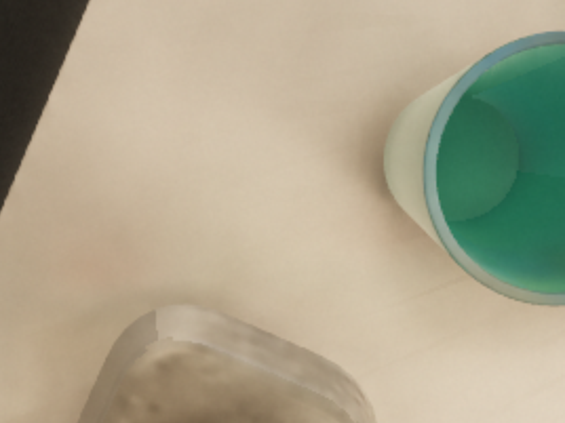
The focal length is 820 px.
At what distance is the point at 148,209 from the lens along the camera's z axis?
0.565 ft

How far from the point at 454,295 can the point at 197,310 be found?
55mm

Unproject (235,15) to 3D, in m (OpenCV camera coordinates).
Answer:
(-0.010, -0.040, 0.170)

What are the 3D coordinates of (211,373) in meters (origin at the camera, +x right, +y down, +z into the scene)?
(-0.014, 0.032, 0.163)

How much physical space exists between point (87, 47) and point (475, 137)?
83mm

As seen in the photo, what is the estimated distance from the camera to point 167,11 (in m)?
0.168

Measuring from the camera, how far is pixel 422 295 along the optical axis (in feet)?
0.586

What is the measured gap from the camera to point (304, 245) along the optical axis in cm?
17.6

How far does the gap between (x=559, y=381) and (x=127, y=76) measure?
0.113 metres

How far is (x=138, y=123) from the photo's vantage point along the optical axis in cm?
17.0

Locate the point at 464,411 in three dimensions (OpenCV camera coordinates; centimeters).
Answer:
(3.9, 4.3, 18.2)

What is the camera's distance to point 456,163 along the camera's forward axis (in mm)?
174

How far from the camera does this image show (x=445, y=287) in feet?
0.587

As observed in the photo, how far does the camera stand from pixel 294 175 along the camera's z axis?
17.4cm

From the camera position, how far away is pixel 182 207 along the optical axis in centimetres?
17.3
